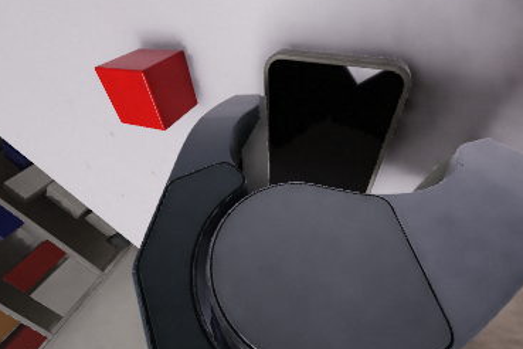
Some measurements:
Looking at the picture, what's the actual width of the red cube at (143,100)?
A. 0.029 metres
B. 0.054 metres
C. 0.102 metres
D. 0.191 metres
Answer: B
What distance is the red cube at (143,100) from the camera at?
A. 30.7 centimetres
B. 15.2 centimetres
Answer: B
